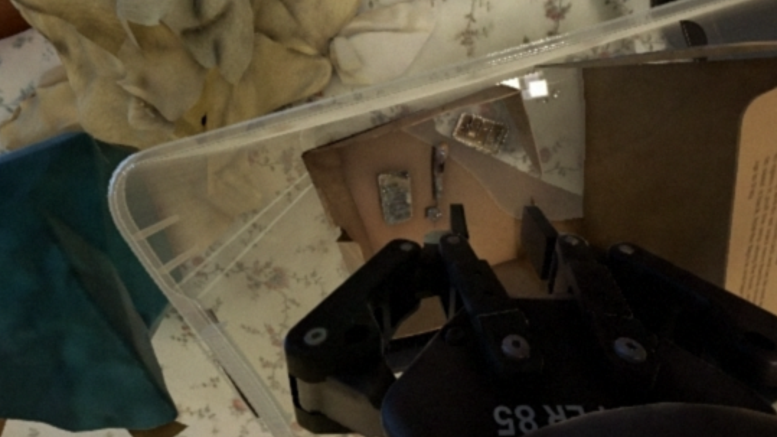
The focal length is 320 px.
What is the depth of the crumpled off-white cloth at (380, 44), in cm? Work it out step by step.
Real size ≈ 13.7 cm
Edges: (331, 61), (433, 27)
Apparent size = √((433 − 331)² + (61 − 27)²) = 108 px
Depth = focal length × real size ÷ apparent size = 320 × 13.7 ÷ 108 = 40.6 cm
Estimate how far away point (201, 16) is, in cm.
26.9
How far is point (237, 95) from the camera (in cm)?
33.7
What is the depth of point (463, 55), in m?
0.421
